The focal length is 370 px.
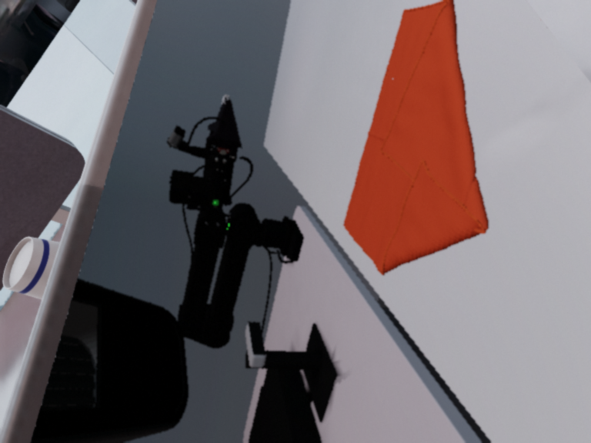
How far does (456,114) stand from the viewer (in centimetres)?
7.5

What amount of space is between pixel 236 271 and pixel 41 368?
0.015 m

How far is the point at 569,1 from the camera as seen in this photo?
0.797ft

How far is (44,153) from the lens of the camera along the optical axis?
0.476 metres

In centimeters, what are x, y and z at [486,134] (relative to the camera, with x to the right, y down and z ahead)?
(4.2, -1.9, 8.2)

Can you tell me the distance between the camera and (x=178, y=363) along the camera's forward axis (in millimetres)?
27

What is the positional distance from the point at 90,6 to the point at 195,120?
3.611 feet

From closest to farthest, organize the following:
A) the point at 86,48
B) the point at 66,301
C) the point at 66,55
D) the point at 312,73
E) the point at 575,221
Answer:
the point at 66,301 < the point at 312,73 < the point at 575,221 < the point at 86,48 < the point at 66,55

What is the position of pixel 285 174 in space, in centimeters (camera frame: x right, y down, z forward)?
(-0.1, -0.5, 4.0)

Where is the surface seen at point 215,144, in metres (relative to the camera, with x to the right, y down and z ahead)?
(-0.008, -0.007, 0.036)

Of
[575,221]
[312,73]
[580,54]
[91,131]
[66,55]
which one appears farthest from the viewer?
[66,55]

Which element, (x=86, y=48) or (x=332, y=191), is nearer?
(x=332, y=191)

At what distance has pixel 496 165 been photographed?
0.261 ft

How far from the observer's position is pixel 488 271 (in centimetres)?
6.2

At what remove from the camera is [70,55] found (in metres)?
0.832

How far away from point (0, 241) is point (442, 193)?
23.97 inches

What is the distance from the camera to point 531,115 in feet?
0.361

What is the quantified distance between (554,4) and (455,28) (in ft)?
0.742

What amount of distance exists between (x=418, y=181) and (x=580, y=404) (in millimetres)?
52

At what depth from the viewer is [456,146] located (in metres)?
0.070

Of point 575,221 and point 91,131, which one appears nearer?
point 575,221

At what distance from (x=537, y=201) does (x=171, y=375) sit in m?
0.092
